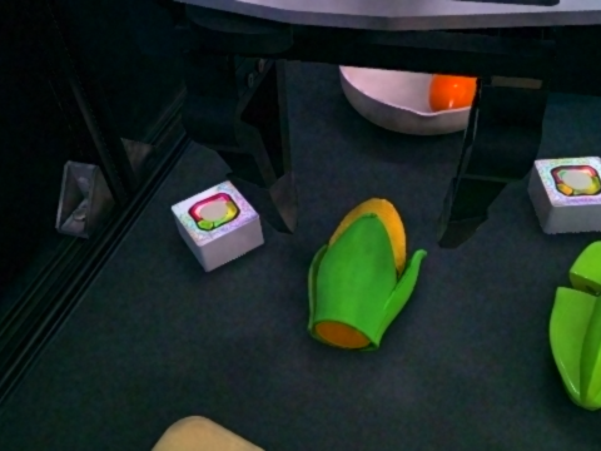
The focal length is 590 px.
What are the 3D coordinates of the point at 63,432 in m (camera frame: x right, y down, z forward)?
(-0.106, 0.093, 0.266)

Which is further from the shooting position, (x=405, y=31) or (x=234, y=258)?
(x=234, y=258)

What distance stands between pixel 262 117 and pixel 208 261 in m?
0.104

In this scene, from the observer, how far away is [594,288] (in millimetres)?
254

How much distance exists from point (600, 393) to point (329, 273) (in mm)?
121

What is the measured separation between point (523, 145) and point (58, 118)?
0.748ft

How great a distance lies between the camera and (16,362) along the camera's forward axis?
0.279 meters

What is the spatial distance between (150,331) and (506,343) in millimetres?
175

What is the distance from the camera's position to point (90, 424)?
0.878ft

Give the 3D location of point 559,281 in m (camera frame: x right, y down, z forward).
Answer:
(0.133, 0.029, 0.298)

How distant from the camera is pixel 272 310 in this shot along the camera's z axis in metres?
0.302

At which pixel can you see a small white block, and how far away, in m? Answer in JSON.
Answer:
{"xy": [574, 191], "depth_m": 0.311}

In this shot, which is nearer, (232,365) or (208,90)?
(208,90)

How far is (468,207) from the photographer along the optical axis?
0.215 m

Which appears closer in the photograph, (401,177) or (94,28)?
(94,28)

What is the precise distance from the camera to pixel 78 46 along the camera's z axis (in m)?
0.281

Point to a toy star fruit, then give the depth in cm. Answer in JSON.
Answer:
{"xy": [589, 338], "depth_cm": 24.0}

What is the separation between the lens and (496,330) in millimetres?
282

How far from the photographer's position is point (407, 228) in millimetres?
333

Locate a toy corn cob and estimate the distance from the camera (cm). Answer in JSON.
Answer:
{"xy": [361, 293], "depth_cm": 25.9}
